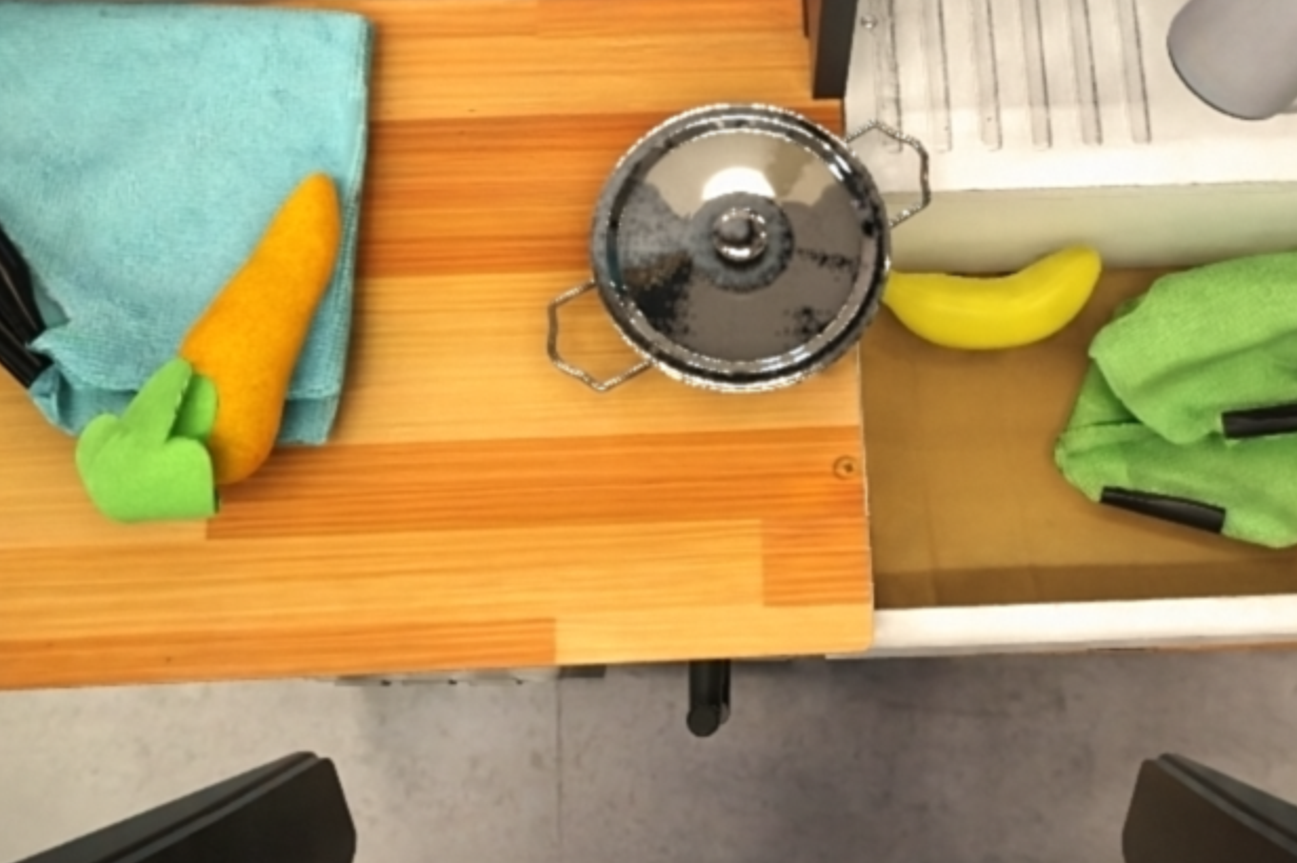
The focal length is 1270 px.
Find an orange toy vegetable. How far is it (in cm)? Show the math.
Location: (167, 436)
Opposite edges: (109, 518), (336, 260)
Apparent size = √((336 − 109)² + (518 − 260)²) = 344 px
True size ≈ 10.6 cm
Distance = focal length × true size / apparent size = 1270 × 10.6 / 344 = 39.1 cm
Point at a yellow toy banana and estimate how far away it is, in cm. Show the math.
Location: (986, 308)
Opposite edges: (897, 315), (1092, 290)
Apparent size = √((1092 − 897)² + (315 − 290)²) = 197 px
True size ≈ 8.1 cm
Distance = focal length × true size / apparent size = 1270 × 8.1 / 197 = 52.2 cm
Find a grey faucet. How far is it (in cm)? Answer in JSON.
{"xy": [1222, 57], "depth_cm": 31.3}
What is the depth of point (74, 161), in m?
0.444
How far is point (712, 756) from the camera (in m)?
0.959
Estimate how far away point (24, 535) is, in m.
0.424
